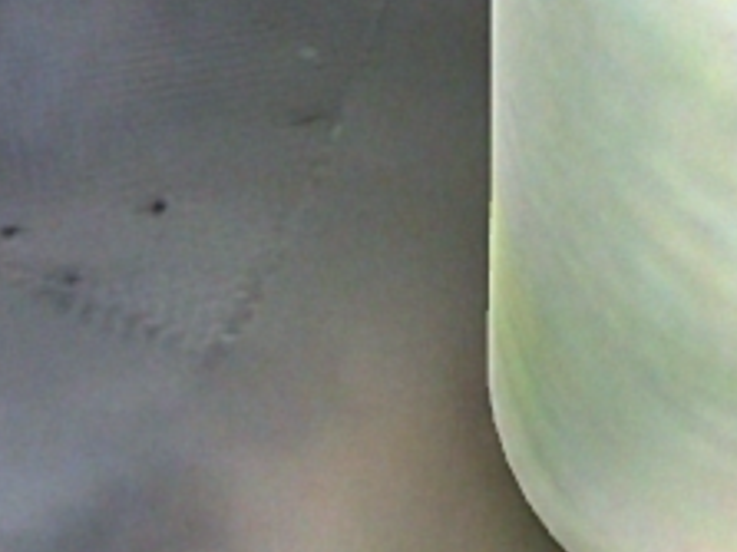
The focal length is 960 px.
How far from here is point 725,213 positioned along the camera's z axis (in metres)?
0.067

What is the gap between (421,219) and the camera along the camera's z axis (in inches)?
6.73

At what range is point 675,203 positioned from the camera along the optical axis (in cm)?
7.1

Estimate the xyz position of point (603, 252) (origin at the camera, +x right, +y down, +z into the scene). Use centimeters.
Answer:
(2.1, -0.2, 8.3)

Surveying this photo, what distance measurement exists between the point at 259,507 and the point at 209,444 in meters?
0.013

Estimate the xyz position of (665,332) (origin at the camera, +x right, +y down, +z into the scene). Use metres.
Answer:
(0.026, 0.005, 0.082)

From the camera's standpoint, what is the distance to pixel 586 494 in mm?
114

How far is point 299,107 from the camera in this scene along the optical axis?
0.624ft

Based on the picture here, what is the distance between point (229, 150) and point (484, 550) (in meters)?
0.088

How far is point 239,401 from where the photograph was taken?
0.155m

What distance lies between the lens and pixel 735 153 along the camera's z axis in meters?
0.063

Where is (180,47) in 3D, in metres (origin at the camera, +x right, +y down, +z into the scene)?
(-0.034, -0.044, 0.203)

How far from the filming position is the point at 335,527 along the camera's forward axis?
5.53 inches

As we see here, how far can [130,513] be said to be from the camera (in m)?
0.147
